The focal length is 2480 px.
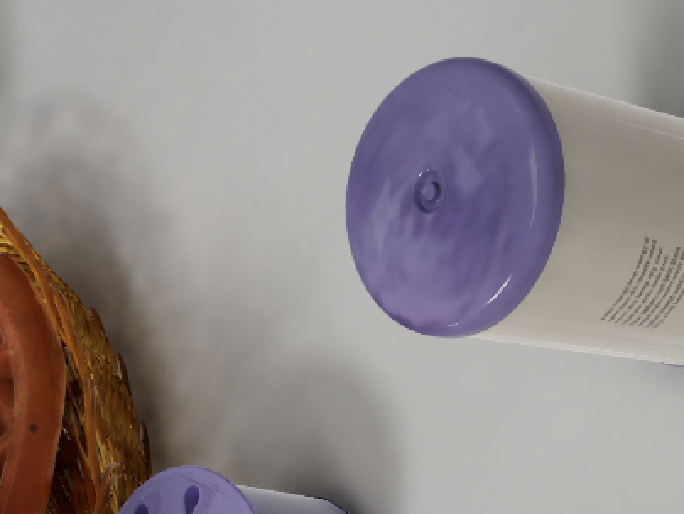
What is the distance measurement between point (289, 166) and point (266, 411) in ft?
0.256

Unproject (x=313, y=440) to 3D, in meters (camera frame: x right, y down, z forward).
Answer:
(-0.009, 0.056, 0.764)

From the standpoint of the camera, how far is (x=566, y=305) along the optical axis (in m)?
0.582

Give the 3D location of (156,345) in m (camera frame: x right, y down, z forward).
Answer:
(-0.062, 0.029, 0.824)

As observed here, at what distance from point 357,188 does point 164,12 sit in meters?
0.265

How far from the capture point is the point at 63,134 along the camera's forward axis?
0.876 m

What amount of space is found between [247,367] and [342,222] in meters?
0.059

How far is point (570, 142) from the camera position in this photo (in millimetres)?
570

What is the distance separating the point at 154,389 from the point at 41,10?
159 millimetres

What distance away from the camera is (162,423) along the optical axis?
2.676ft

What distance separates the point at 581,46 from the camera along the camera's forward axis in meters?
0.707

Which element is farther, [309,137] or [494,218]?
[309,137]

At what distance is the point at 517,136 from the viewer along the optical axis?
1.852 feet

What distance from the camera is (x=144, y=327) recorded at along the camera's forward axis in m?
0.829

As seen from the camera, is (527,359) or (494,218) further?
(527,359)

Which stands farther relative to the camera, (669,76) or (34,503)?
(34,503)

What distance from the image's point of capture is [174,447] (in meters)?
0.810
